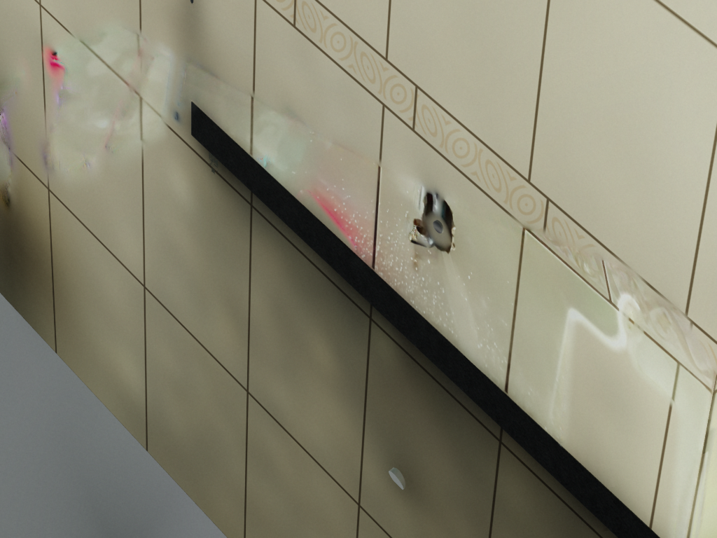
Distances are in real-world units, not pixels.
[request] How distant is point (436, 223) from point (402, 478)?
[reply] 0.60 metres
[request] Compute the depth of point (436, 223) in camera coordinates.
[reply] 4.21 metres
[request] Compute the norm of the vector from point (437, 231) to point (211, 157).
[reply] 0.67 metres
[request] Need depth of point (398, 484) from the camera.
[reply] 4.66 metres
